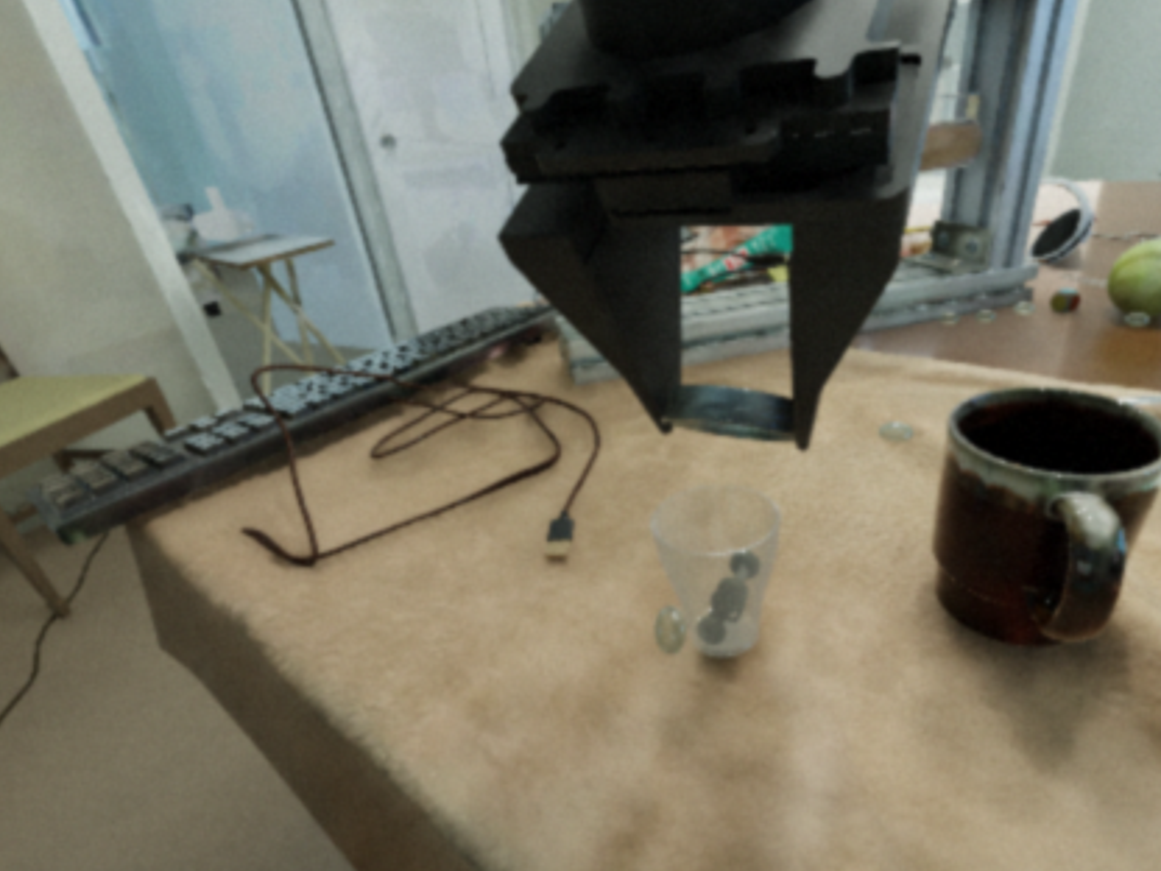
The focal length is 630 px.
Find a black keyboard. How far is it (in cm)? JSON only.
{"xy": [258, 436], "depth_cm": 46.8}
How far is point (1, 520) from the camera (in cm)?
138.8
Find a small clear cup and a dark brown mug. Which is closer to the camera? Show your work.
Small clear cup: pixel (710, 582), depth ≈ 23.7 cm
Dark brown mug: pixel (1067, 501), depth ≈ 20.9 cm
Compare the depths: 20.9 < 23.7
Closer to the camera: dark brown mug
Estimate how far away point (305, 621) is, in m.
0.317
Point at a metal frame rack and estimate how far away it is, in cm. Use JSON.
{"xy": [1017, 118], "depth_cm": 53.9}
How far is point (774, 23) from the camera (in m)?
0.120
